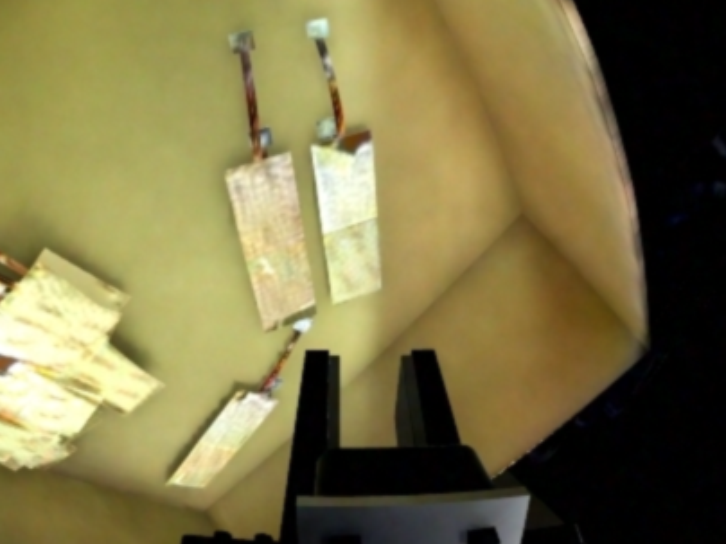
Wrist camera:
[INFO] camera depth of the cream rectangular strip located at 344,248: 0.189 m
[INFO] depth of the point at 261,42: 0.137 m
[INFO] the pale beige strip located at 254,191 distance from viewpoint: 0.159 m
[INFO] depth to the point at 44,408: 0.147 m
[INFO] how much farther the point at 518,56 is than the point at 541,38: 0.026 m
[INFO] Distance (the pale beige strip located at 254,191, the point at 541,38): 0.103 m
